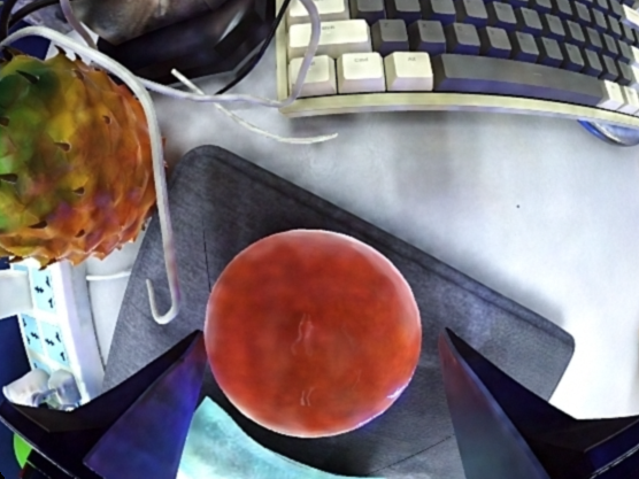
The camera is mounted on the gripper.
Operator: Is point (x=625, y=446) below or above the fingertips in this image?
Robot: below
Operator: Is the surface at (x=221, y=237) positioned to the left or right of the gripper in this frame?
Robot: left
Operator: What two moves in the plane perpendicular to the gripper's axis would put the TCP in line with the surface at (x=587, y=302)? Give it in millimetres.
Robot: right 193 millimetres, down 39 millimetres
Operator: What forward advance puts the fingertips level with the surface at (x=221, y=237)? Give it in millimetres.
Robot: 51 millimetres
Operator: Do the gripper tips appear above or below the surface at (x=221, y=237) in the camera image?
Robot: below
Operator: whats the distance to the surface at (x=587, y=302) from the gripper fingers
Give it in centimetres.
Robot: 20.2 centimetres
